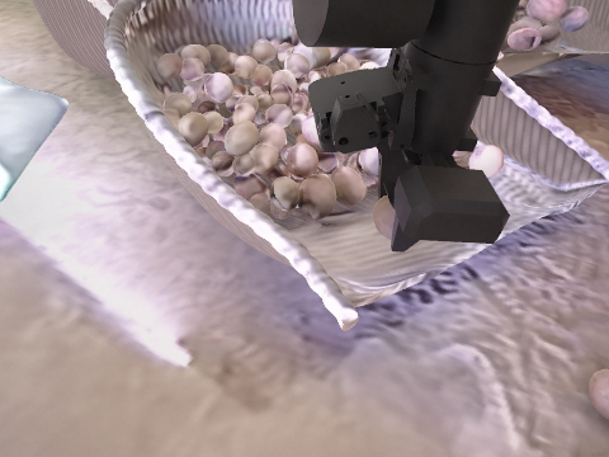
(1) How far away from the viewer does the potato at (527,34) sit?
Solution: Around 81 cm.
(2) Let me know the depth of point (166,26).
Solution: About 68 cm.
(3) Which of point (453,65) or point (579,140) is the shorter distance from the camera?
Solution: Point (453,65).
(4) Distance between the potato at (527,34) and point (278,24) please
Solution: About 40 cm.
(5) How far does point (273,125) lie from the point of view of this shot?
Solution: About 55 cm.
